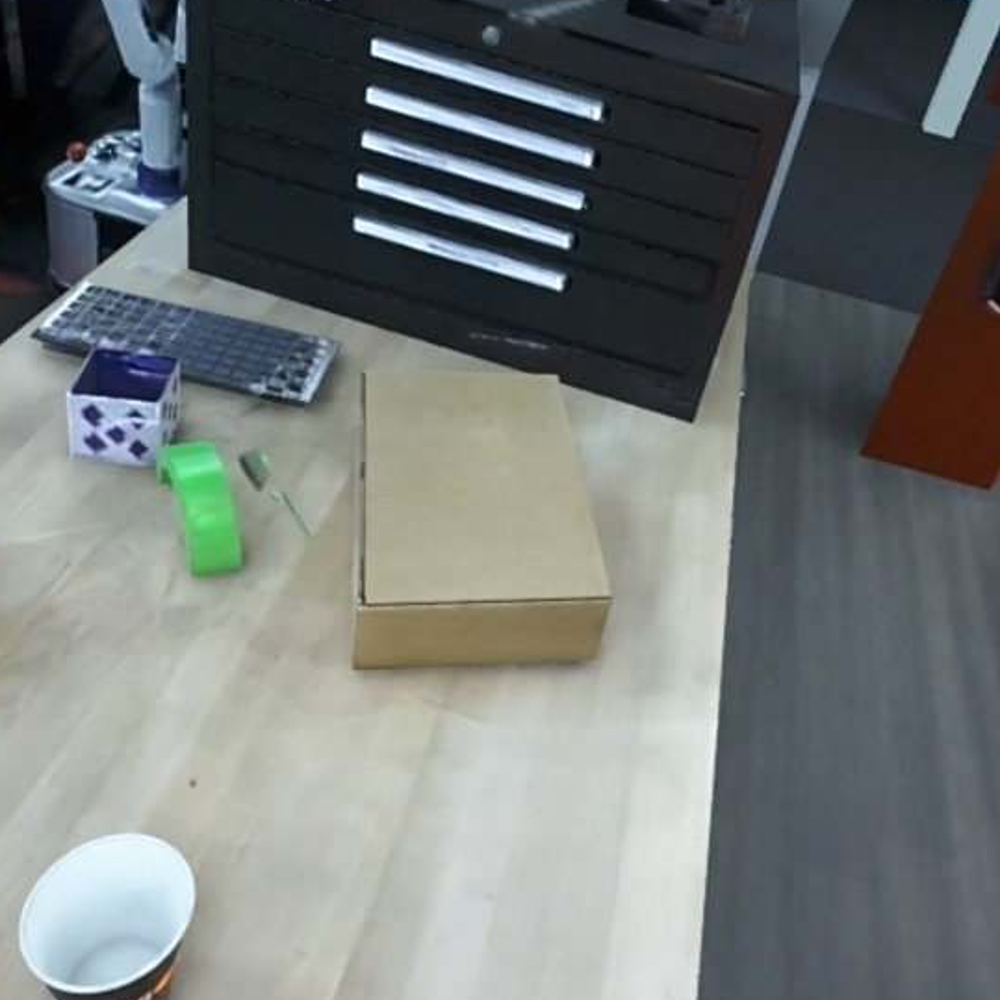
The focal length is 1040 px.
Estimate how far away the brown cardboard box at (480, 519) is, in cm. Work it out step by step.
Physical span ≈ 21.3 cm
Edge pixels: (354, 519), (593, 519)
Apparent span = 593 - 354 = 239 px
Depth = focal length × physical span / apparent span = 1040 × 21.3 / 239 = 92.7 cm
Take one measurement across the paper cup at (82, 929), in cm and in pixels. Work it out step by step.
Physical span ≈ 8.7 cm
Edge pixels: (22, 913), (177, 956)
Apparent span = √((177 - 22)² + (956 - 913)²) = 161 px
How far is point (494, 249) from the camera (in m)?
1.198
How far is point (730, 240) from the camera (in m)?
1.136
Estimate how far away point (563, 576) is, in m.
0.895
